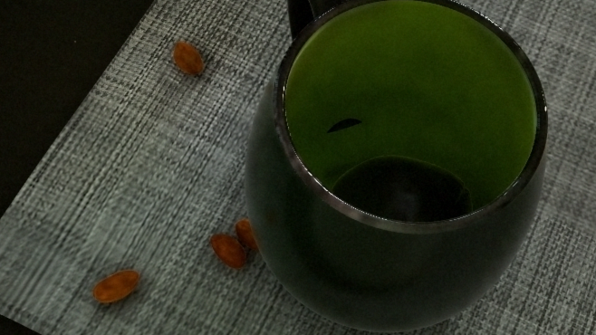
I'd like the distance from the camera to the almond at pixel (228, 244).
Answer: 0.380 m.
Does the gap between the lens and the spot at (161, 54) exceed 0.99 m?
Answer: no
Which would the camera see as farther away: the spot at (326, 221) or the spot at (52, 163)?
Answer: The farther one is the spot at (52, 163).
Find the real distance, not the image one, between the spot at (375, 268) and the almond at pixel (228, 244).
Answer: It comes to 0.106 m.
